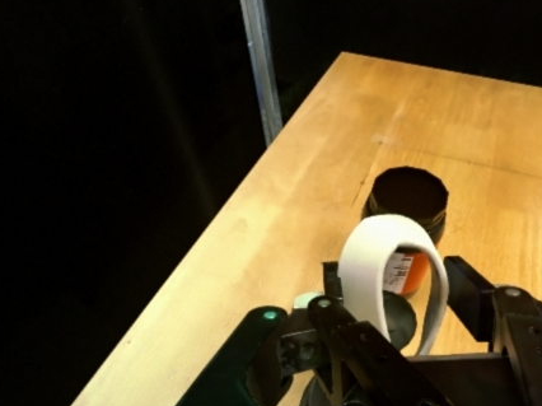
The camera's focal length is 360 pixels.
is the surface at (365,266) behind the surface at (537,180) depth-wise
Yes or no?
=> no
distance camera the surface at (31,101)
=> about 43.1cm
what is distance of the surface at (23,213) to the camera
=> about 45.7cm
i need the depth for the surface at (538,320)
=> about 8.7cm
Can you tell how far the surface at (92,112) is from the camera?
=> about 50.9cm
